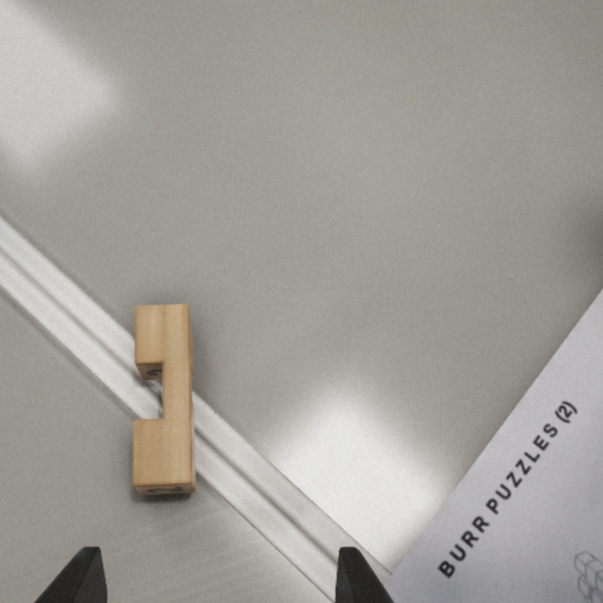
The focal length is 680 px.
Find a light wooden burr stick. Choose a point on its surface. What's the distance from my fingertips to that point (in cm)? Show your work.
Where the fingertips would meet: at (220, 569), depth ≈ 12.2 cm
Light wooden burr stick: at (163, 325), depth ≈ 23.0 cm
Ahead = object depth − fingertip depth = 23.0 − 12.2 = 10.8 cm
Right of the fingertips ≈ -2.4 cm
Down from the fingertips ≈ -4.6 cm
Straight-line distance = √(ahead² + right² + down²) = √(10.8² + (-2.4)² + (-4.6)²) = 12.0 cm
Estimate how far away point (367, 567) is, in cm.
11.0
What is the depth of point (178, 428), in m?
0.217
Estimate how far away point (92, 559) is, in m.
0.113
